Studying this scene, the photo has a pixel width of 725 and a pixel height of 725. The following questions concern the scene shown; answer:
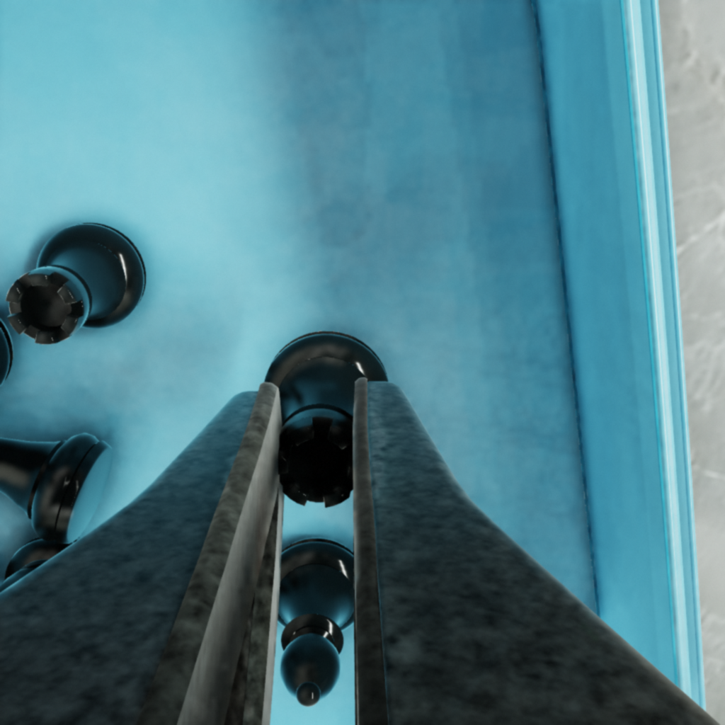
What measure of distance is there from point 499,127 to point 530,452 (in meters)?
0.06

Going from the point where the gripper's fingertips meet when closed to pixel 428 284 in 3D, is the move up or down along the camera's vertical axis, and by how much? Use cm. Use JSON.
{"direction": "up", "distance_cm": 2.3}

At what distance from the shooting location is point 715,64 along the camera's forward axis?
145 mm

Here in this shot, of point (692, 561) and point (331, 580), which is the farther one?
point (331, 580)

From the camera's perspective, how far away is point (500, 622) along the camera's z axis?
50 millimetres

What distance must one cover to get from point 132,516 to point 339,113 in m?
0.10

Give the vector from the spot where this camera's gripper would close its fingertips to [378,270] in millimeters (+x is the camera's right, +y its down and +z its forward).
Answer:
(8, -25, 45)

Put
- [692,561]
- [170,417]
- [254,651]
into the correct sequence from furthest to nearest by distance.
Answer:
[170,417]
[692,561]
[254,651]

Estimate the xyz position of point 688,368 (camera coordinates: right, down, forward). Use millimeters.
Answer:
(61, 1, 160)

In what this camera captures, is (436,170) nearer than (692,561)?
No

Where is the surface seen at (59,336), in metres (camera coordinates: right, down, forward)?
(-0.045, -0.004, 0.127)

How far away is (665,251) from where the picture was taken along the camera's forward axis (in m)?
0.10

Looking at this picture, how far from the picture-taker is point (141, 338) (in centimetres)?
15.4

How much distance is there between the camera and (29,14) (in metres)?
0.14

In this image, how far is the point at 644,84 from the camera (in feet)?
0.29

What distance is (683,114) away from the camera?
14.7 centimetres

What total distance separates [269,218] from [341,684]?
0.317 feet

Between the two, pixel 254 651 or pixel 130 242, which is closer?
pixel 254 651

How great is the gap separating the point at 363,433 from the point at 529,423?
0.272ft

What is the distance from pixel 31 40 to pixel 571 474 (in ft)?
0.40

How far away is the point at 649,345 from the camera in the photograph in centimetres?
9.8

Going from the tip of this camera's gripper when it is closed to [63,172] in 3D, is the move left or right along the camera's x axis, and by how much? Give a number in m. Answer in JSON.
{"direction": "left", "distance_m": 0.046}

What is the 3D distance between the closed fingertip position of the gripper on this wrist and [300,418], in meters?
0.007

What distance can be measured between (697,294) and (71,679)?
0.14 m

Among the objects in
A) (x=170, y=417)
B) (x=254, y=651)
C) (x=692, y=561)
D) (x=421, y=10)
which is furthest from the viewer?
(x=170, y=417)

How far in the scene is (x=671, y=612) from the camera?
0.11 metres

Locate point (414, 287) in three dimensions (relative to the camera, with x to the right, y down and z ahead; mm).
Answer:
(9, -13, 152)
